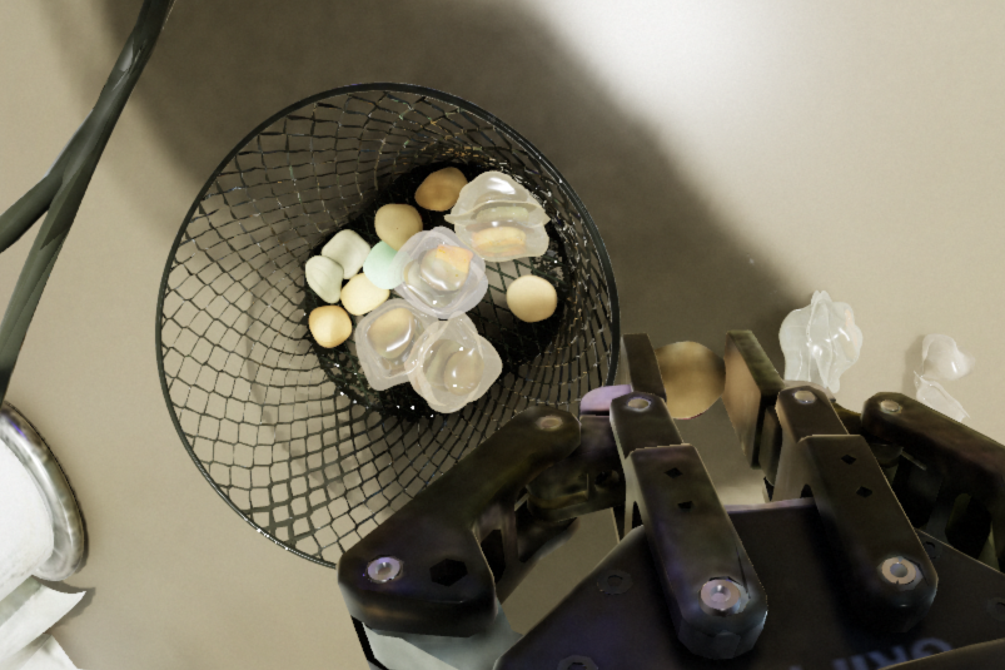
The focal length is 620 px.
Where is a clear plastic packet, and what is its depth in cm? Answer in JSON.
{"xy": [488, 228], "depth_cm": 26.6}
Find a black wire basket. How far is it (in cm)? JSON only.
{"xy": [412, 416], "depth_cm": 33.1}
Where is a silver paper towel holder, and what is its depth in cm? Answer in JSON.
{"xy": [10, 426], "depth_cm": 34.1}
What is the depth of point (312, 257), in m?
0.298
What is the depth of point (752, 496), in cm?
33.9
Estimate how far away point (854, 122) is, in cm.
27.7
